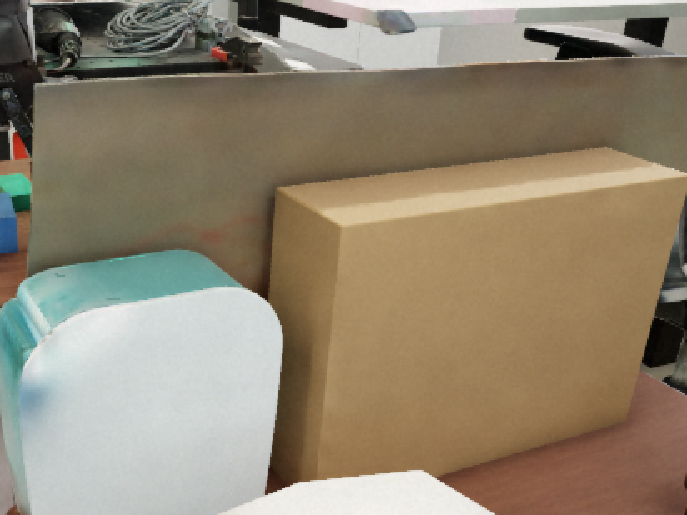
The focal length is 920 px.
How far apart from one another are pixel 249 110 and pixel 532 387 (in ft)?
1.027

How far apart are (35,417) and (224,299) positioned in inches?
5.23

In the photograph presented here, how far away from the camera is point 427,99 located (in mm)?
663

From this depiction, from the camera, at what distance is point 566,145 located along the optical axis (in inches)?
30.30

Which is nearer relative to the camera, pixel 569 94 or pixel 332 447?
pixel 332 447

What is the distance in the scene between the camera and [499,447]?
733mm

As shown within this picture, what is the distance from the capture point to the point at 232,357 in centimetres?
57.6

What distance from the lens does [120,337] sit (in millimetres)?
523

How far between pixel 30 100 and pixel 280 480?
339 mm

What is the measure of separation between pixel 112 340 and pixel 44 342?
0.041 meters

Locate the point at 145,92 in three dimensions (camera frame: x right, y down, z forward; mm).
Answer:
(-118, -98, 540)

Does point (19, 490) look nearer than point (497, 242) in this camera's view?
Yes

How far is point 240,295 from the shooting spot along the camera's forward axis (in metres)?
0.562

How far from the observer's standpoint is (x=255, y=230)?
2.119 feet

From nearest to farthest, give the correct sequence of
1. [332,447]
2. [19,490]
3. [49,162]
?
[49,162]
[19,490]
[332,447]

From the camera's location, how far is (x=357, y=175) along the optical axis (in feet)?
2.193

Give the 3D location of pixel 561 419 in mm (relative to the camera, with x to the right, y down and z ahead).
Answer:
(170, 130, 762)
